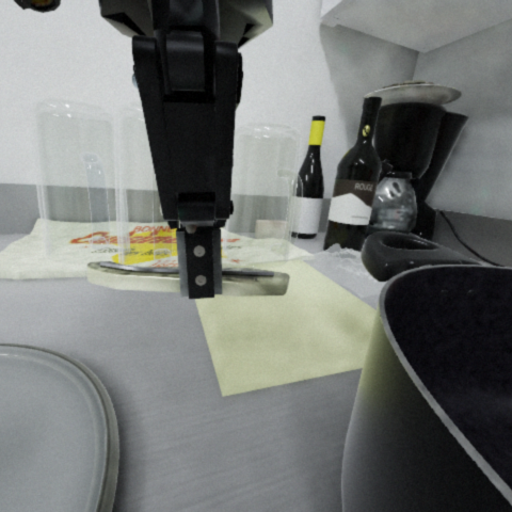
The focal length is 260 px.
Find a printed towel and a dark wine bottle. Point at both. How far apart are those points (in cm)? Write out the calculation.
Printed towel: pixel (31, 262), depth ≈ 36.5 cm
Dark wine bottle: pixel (354, 206), depth ≈ 48.1 cm
Difference in the image plane ≈ 51.9 cm
Depth difference = 48.1 - 36.5 = 11.6 cm
Straight-line distance = √(difference in the image plane² + depth difference²) = √(51.9² + 11.6²) = 53.2 cm
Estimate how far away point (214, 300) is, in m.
0.306
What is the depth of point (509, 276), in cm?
16.3
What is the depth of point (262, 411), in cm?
17.0
